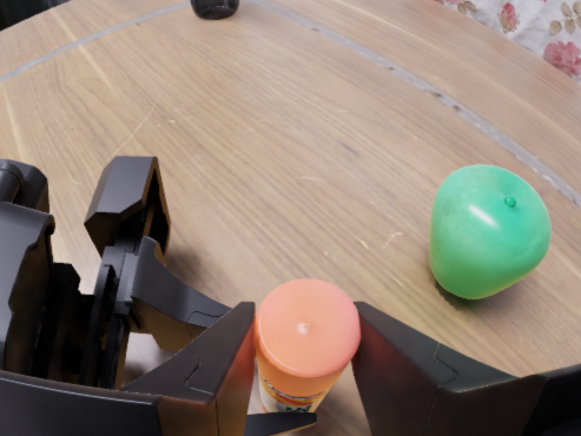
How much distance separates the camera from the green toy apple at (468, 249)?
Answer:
approximately 170 mm
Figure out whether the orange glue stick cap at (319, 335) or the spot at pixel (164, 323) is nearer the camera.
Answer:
the orange glue stick cap at (319, 335)
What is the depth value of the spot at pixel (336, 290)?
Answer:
approximately 98 mm
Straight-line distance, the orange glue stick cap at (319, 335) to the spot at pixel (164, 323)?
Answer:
approximately 77 mm
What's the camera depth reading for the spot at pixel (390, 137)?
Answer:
approximately 304 mm
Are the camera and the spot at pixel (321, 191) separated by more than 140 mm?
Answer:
yes
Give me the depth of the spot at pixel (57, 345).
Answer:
approximately 112 mm
